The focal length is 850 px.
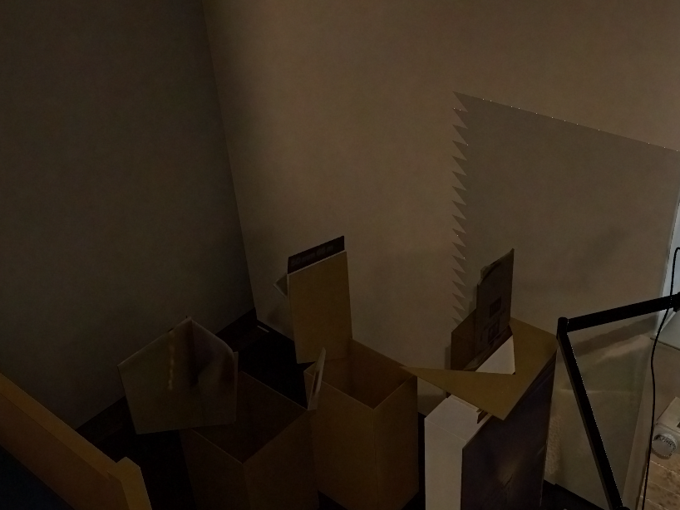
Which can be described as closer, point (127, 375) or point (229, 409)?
point (127, 375)

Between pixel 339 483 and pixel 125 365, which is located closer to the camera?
pixel 125 365

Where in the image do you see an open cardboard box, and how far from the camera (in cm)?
[381, 477], 261.5 cm

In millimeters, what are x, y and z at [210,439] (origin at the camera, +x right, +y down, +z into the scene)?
(-420, 601, 2745)

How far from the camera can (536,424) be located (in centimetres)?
244.1

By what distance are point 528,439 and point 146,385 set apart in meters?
1.09

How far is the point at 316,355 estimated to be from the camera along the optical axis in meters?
2.61

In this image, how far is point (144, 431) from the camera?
7.901 feet

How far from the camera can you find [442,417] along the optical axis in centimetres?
218.4

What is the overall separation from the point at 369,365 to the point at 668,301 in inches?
42.74

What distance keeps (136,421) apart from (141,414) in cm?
2.4

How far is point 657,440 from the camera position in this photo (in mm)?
2213

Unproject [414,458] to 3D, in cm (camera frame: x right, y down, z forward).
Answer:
(24.2, 66.5, 275.2)

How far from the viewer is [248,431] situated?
2.89m

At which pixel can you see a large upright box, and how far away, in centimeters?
[463, 469], 213.1 centimeters

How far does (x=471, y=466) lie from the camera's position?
216.6cm

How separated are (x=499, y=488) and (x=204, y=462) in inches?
35.10

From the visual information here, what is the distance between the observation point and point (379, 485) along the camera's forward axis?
262.5cm

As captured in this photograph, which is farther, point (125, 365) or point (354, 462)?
point (354, 462)
